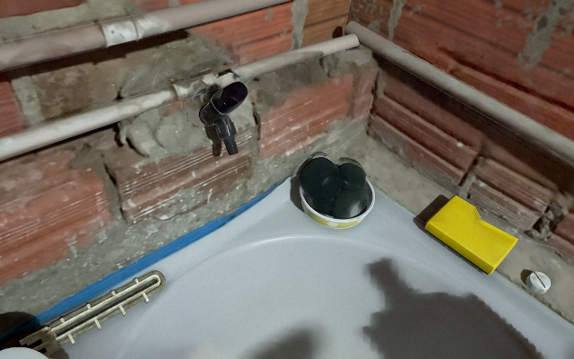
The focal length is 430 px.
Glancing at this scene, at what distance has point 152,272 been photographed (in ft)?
1.740

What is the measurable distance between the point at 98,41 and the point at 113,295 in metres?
0.282

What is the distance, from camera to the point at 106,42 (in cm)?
42.2

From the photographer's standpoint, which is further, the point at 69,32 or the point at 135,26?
the point at 135,26

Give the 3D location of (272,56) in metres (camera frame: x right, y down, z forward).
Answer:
(-0.019, -0.161, 0.565)

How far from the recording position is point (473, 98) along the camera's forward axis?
0.548m

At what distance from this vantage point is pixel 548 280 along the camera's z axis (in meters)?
0.560

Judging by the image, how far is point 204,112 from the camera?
0.461 metres

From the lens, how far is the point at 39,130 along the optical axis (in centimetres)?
40.8

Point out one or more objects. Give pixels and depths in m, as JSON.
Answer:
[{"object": "beige slotted plastic strip", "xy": [145, 286], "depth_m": 0.526}, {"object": "yellow block", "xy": [483, 246], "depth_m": 0.583}, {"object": "black tap", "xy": [206, 114], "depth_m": 0.460}, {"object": "small white cap", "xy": [539, 283], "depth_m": 0.557}, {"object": "beige wall pipes", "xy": [199, 83], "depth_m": 0.501}]

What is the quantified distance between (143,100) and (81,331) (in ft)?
0.860

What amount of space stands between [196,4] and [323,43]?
0.673 feet

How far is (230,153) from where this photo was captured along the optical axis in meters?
0.473

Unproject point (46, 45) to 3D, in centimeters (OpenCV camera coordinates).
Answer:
(-21.7, -12.1, 38.8)

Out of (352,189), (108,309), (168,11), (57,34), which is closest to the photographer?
(57,34)

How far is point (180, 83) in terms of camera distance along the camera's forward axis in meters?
0.492

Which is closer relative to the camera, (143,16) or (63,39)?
(63,39)

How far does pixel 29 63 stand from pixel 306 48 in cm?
34.2
